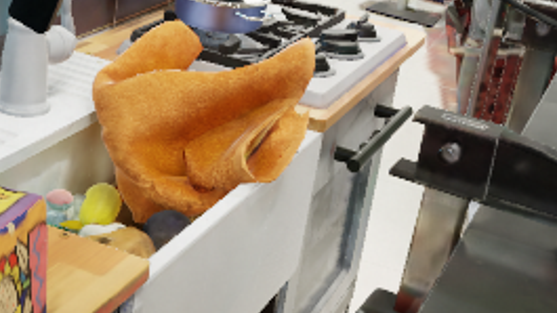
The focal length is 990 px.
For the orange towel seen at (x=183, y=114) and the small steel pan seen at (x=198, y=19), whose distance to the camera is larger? It's the small steel pan.
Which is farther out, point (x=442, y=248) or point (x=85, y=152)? The more distant is point (x=85, y=152).
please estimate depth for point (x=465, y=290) Roughly 36.4 centimeters.
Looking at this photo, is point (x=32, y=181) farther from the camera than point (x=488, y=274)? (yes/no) Yes
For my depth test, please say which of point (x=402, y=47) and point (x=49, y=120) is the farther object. Point (x=402, y=47) is more distant.
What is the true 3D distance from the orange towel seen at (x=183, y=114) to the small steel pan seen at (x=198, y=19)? Around 20.2 centimeters.
